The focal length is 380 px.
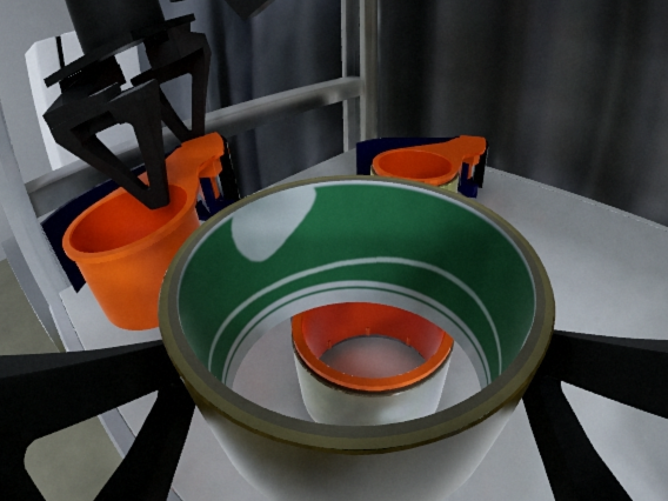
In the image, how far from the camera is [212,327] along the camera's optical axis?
9.8 centimetres

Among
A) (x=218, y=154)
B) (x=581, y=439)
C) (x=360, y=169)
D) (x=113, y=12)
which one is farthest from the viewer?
(x=360, y=169)

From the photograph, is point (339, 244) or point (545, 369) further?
point (339, 244)

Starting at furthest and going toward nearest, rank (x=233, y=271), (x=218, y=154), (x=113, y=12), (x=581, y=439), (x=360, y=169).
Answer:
(x=360, y=169)
(x=218, y=154)
(x=113, y=12)
(x=233, y=271)
(x=581, y=439)

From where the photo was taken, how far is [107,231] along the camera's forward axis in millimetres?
211

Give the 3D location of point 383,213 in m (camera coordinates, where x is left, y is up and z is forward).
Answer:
(-0.015, 0.011, 0.117)

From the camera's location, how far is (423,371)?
0.522 feet

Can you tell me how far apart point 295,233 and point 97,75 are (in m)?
0.175

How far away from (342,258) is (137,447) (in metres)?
0.086

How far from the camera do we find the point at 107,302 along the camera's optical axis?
0.175 metres

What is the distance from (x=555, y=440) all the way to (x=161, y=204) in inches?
8.71

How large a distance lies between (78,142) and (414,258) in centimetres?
18.1

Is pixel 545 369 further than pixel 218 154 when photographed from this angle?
No

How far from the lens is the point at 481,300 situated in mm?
104

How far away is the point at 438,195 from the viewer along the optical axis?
0.105 meters

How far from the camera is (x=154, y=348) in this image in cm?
7.3

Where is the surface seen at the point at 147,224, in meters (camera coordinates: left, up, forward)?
(0.121, 0.015, 0.228)

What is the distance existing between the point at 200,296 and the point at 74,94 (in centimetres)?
16.9

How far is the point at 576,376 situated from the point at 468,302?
5.2 cm

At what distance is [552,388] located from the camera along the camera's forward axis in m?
0.074

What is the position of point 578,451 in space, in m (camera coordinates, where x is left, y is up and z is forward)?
(-0.050, -0.043, 0.061)

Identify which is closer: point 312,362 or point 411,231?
point 411,231

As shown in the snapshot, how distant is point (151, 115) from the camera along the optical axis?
0.168 metres
